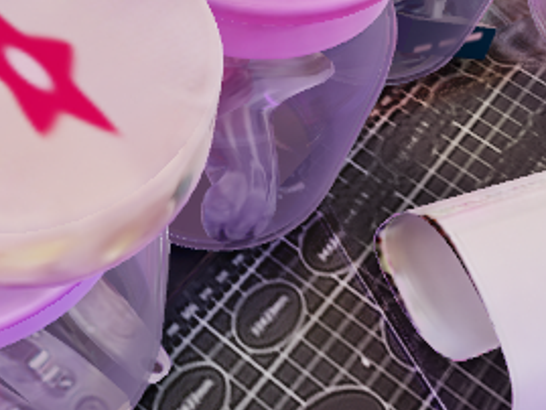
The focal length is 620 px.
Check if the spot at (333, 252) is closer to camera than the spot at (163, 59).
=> no
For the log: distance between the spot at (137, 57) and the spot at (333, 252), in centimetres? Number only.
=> 16.1
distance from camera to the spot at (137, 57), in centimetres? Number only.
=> 11.1
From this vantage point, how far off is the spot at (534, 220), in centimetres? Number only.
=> 22.2
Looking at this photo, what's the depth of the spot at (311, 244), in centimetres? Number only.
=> 25.7
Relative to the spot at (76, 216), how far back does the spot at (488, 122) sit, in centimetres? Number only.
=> 21.9
